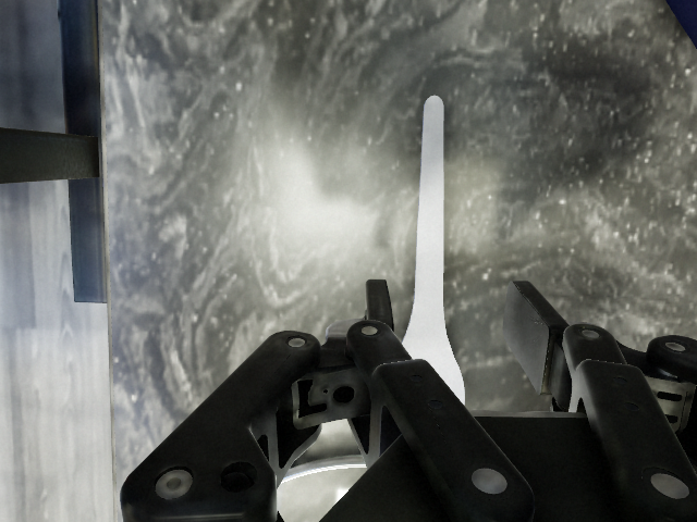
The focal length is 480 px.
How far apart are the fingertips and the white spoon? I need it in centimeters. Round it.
I estimate 4cm.
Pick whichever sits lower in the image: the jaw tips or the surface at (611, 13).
In the image, the jaw tips appear lower than the surface at (611, 13).
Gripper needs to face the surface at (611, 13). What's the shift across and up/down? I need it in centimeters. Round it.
Correction is 7cm to the right and 10cm up.
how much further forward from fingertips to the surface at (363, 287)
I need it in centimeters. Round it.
3cm in the pointing direction.
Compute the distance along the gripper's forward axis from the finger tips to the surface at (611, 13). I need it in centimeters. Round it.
Around 5cm forward.
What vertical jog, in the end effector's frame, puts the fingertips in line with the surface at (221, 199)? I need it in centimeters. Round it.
Move 3cm up.
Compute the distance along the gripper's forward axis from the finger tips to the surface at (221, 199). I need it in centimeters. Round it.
About 4cm.
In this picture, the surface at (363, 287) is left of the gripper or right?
The answer is left.
